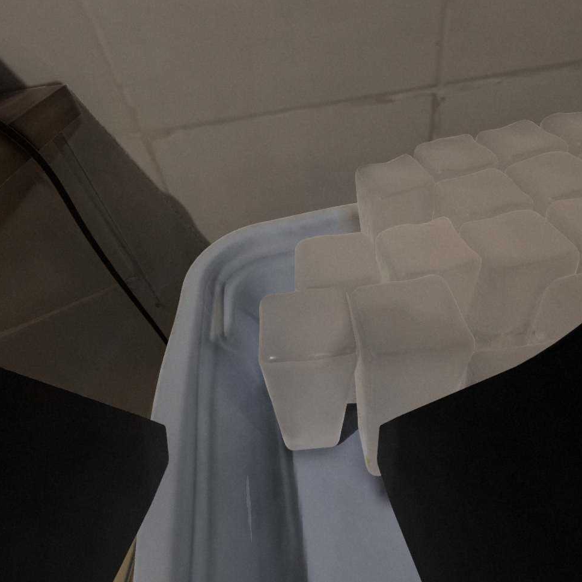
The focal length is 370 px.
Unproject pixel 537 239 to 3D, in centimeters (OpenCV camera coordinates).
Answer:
(11.4, -2.4, 17.4)

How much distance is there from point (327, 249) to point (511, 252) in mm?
84

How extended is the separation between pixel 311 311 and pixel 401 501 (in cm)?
8.5

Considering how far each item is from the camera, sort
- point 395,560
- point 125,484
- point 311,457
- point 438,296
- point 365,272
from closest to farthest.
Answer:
point 125,484 → point 438,296 → point 365,272 → point 395,560 → point 311,457

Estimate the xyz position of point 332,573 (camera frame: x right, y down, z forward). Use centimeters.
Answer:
(2.2, 15.0, 19.9)

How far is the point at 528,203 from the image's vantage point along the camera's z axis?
19.6cm

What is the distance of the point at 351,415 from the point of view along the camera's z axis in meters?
0.257

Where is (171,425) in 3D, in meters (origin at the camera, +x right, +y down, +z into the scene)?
(-0.059, 0.066, 0.182)

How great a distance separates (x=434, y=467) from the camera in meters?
0.065

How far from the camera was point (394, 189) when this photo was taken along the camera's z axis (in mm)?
223

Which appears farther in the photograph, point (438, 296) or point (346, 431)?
point (346, 431)

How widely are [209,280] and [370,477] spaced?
16.4cm

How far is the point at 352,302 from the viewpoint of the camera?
0.160 m

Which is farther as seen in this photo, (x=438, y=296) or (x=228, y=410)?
(x=228, y=410)

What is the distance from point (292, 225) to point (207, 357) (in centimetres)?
11.7

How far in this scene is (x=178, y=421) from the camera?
184 millimetres

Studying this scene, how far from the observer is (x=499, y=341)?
18.9cm

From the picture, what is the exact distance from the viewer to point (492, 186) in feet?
0.682

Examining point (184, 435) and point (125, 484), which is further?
point (184, 435)

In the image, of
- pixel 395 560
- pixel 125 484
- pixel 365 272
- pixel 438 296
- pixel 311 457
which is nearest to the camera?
pixel 125 484

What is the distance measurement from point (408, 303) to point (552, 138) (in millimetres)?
164

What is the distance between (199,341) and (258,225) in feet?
0.352

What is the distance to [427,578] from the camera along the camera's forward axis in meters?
0.069
